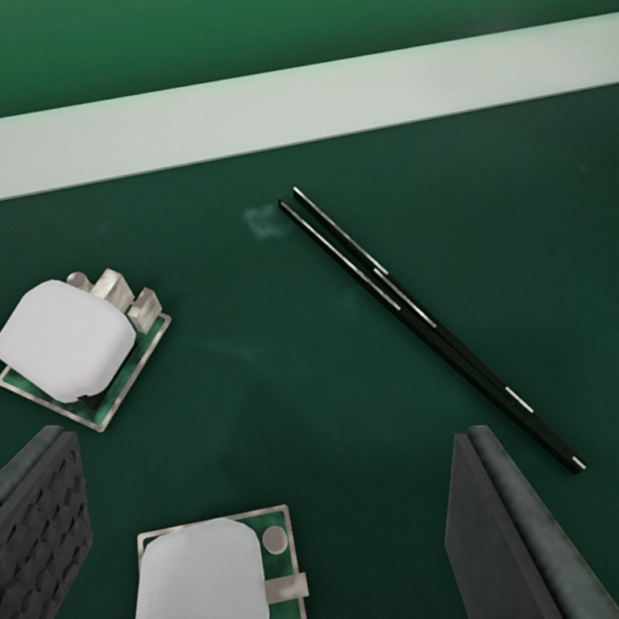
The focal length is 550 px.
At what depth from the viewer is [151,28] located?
0.248 metres

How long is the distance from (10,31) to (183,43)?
78 millimetres

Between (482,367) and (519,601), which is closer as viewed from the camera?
(519,601)

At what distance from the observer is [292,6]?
25.6cm

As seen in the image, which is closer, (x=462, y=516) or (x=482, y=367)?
(x=462, y=516)

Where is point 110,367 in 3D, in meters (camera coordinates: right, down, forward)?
(-0.057, 0.017, 0.155)

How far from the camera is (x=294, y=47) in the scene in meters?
0.243

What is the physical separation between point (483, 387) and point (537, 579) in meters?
0.104

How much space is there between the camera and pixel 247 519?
0.150m

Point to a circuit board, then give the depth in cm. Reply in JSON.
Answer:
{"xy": [80, 367], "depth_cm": 14.9}

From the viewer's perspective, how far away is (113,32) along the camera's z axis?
9.71 inches

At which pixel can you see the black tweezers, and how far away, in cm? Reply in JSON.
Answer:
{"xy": [431, 334], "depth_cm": 17.4}

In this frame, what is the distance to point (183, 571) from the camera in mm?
127

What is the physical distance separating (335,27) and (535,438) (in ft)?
0.643

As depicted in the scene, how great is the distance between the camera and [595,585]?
0.206 ft

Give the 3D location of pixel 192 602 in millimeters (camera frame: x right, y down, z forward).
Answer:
(-27, 66, 124)

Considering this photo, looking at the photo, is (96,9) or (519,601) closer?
(519,601)

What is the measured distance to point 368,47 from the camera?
0.799ft
